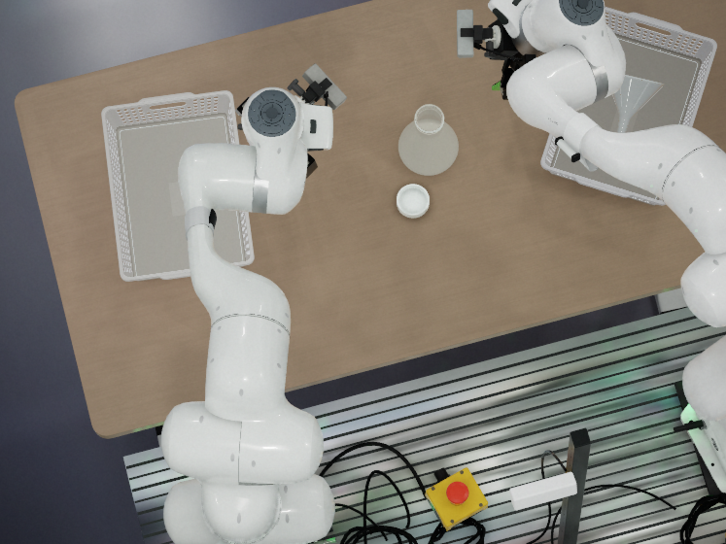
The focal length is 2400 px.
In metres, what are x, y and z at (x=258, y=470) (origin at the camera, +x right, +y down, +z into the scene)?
(-0.144, 0.272, 3.290)

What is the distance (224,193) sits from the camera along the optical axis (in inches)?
134.82

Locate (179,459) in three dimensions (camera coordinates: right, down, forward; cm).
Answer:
(-25.2, 25.7, 329.2)

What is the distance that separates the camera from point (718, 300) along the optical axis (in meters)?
3.335

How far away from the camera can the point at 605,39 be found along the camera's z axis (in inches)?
137.71

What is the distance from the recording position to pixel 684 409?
399.0cm

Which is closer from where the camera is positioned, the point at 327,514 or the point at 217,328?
the point at 217,328

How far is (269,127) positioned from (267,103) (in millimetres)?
37

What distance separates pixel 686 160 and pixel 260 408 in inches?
27.03

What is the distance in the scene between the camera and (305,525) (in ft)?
11.771

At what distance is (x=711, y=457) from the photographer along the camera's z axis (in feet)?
13.024

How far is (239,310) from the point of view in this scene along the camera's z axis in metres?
3.288

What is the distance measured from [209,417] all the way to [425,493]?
765 mm

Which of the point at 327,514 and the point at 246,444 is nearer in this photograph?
the point at 246,444

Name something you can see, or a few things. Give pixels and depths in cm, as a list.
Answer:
- clear plastic funnel (640, 89): 394.0 cm
- emergency stop button (450, 500): 387.5 cm
- translucent white conical flask (421, 137): 388.3 cm
- small white round lid (415, 204): 397.6 cm
- white basket (146, 227): 397.3 cm

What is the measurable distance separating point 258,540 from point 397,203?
29.67 inches

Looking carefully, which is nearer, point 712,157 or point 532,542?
point 712,157

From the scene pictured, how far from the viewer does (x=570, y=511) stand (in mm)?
3640
